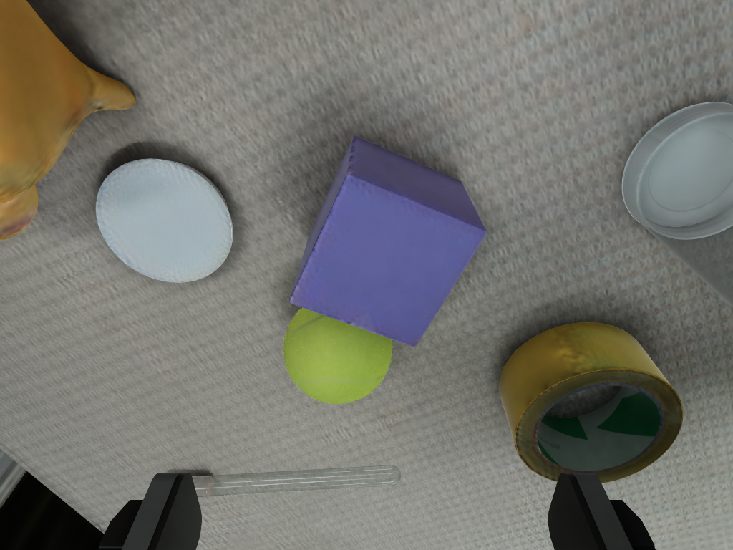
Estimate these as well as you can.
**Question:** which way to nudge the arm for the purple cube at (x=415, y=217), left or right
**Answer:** right

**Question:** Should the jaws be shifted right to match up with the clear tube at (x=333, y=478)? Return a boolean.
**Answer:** False

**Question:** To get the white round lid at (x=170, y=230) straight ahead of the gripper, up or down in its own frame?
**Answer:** down

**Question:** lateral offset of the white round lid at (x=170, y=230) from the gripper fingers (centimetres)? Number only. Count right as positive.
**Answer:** -11.5

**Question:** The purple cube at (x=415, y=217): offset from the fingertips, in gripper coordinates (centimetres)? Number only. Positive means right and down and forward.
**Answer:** 1.9, -1.9, 11.6

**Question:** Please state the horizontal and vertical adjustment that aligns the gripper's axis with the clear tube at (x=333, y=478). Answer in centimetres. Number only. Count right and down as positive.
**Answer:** -2.9, 23.1

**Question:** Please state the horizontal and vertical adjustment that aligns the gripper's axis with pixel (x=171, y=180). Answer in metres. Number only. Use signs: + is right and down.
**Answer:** -0.108, -0.015

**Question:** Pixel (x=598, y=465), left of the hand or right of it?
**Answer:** right

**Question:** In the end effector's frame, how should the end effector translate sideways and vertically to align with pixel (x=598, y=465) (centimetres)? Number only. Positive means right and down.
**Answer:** 15.5, 17.4

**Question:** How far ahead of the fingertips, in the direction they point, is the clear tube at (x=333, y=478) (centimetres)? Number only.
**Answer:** 17.6

